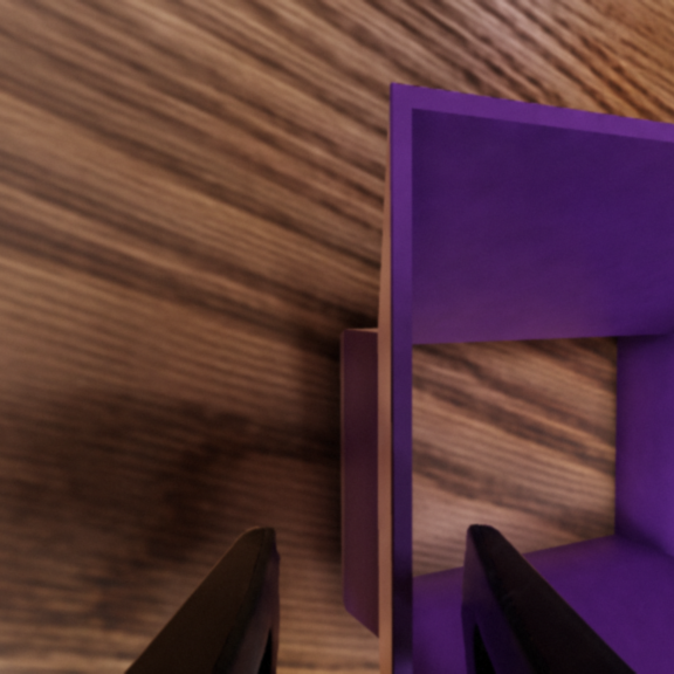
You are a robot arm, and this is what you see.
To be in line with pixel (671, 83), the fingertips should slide three inches to the right.
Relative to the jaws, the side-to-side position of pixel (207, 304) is one inch to the left.
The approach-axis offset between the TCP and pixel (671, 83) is five inches.
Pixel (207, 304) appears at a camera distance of six inches.
